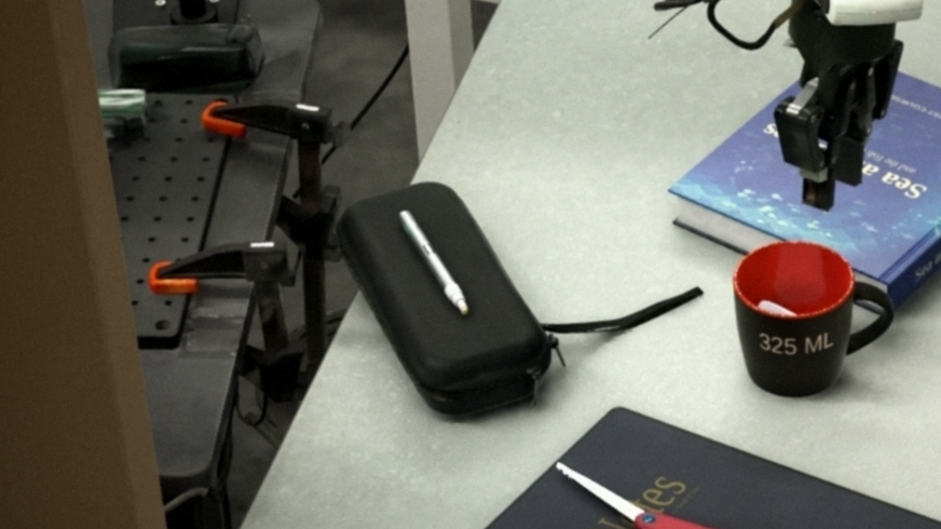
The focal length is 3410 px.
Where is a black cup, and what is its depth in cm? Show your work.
Pixel: (780, 369)
Opposite edges: (745, 363), (847, 261)
Span in the image = sqrt((847 - 745)**2 + (363 - 261)**2) = 144 px
Real span ~ 10.7 cm
Distance = focal length * real span / span in the image = 3410 * 10.7 / 144 = 253.4 cm
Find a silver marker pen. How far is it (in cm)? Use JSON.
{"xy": [458, 300], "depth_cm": 251.4}
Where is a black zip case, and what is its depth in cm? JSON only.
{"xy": [482, 365], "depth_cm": 247.7}
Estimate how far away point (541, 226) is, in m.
2.68
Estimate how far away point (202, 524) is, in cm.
254.9
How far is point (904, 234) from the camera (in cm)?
260.8
